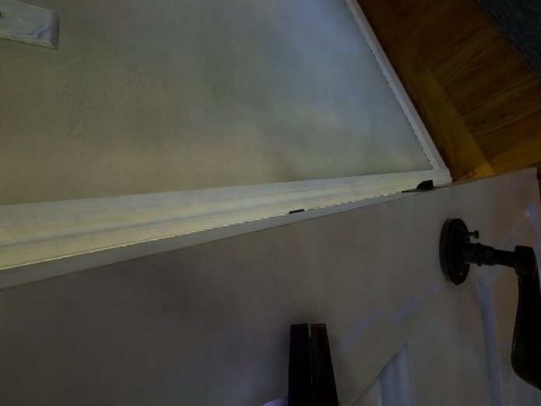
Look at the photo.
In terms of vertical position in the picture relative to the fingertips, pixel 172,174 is further up.
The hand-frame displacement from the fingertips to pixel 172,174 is 21.2 centimeters to the left, 6.0 centimeters up and 23.9 centimeters forward.
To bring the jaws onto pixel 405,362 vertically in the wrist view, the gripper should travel 6.1 centimeters down.
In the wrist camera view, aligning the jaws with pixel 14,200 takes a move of 33.2 centimeters to the left and 3.7 centimeters up.
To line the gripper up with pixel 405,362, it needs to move 7.2 centimeters to the right.
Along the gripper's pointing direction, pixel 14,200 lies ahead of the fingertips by 14.1 centimeters.
